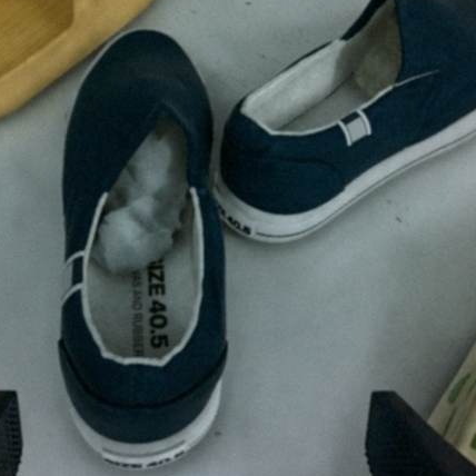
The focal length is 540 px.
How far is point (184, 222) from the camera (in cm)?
28.7
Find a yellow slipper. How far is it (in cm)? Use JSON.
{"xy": [2, 51], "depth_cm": 38.8}
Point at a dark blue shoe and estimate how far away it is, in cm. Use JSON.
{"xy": [131, 339], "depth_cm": 24.7}
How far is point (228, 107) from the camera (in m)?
0.372
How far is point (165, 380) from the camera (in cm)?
17.8
